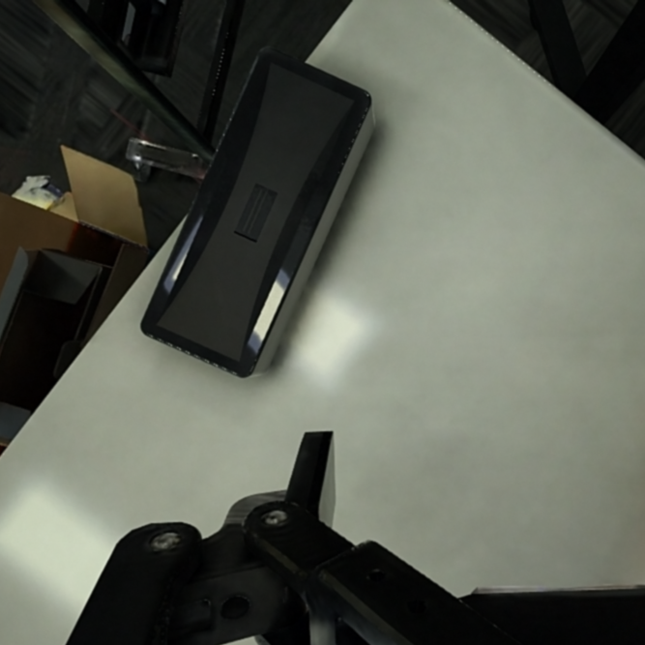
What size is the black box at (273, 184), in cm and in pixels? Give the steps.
True size ≈ 12.2 cm
Endpoints: (197, 358), (324, 71)
Size in the image = √((324 - 197)² + (358 - 71)²) = 314 px
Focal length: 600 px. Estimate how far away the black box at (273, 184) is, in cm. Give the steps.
Depth = focal length × true size / size in the image = 600 × 12.2 / 314 = 23.3 cm
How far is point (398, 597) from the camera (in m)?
0.083
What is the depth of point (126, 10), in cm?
73.8
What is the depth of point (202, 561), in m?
0.107
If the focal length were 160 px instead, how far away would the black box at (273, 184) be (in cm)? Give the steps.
Depth = focal length × true size / size in the image = 160 × 12.2 / 314 = 6.2 cm
